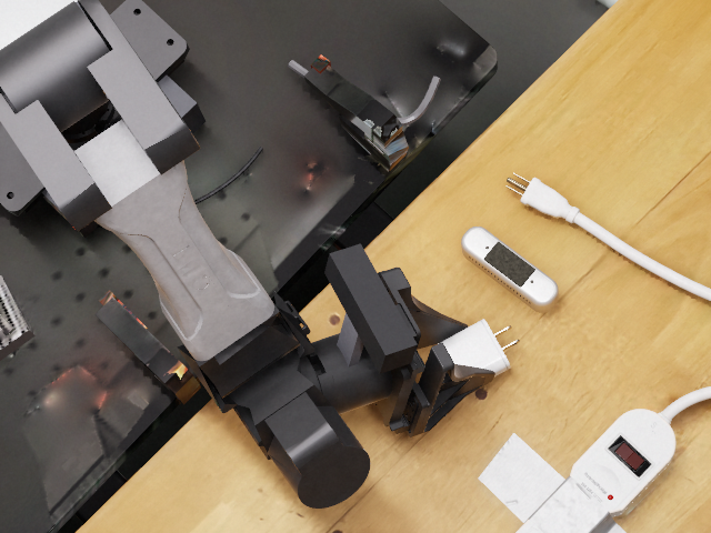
<question>Range to the white power cord near x=553, y=200, in m? No need to be exact.</question>
<answer>1.5 metres</answer>
<question>Tell me the distance between the camera and pixel x=481, y=479. [m] No need to be exact.</question>
<answer>1.4 metres</answer>
<question>Estimate the true distance between pixel x=687, y=60 and the white charger near x=472, y=339. [m] No need to be exact.</question>
<answer>0.3 metres</answer>
<question>Pixel x=212, y=481 to pixel x=38, y=107, how far, in m? No need to be exact.</question>
<answer>0.5 metres</answer>
<question>Depth to the white charger near x=472, y=339, please. [m] No need to be exact.</question>
<answer>1.4 metres</answer>
<question>From this vantage point, how far off is the white rounded bar near x=538, y=293, in m? No need to be exact.</question>
<answer>1.4 metres</answer>
<question>Could you estimate how far pixel x=620, y=293 is from the camera, in m? No need to be exact.</question>
<answer>1.4 metres</answer>
<question>depth of pixel x=702, y=150
[m] No need to be exact.</question>
<answer>1.5 metres</answer>
